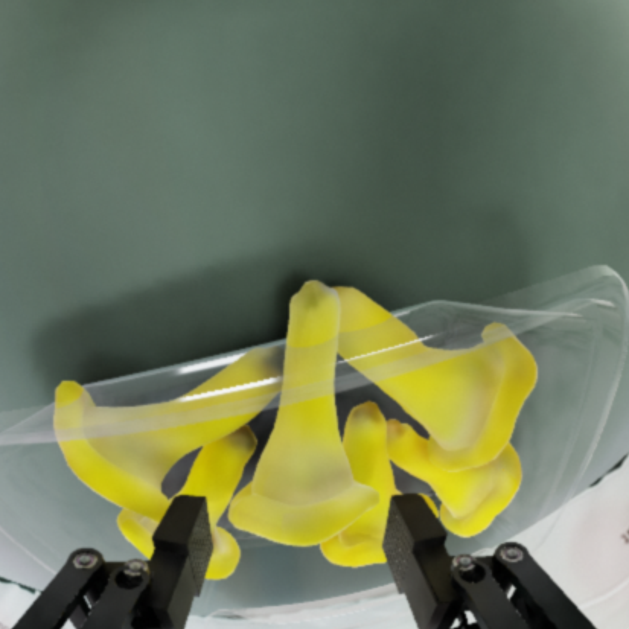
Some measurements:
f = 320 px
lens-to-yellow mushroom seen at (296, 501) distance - 61mm
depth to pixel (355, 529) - 88mm
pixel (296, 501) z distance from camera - 61mm
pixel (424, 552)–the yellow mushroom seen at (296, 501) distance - 30mm
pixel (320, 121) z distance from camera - 63mm
